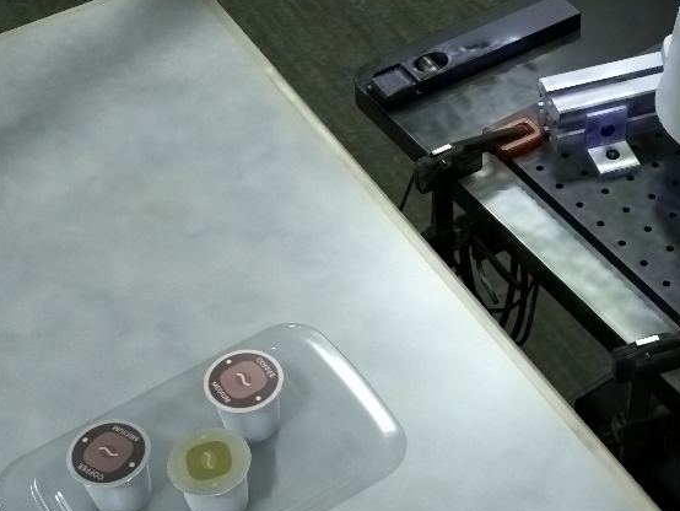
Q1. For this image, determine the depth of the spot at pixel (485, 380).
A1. 91.1 centimeters

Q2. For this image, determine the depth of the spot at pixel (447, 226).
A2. 110.8 centimeters

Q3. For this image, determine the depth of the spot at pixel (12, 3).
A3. 253.6 centimeters

